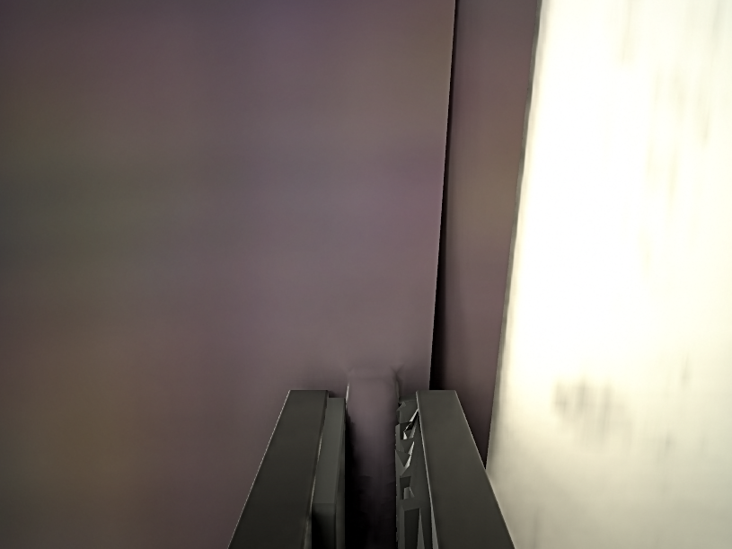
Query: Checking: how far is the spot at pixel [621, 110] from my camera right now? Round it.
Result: about 0.18 m
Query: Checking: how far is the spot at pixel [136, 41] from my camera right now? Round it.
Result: about 0.17 m
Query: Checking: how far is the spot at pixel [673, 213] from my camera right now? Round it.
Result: about 0.18 m
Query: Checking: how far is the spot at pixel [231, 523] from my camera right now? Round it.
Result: about 0.18 m
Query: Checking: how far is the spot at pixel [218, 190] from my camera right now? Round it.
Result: about 0.17 m
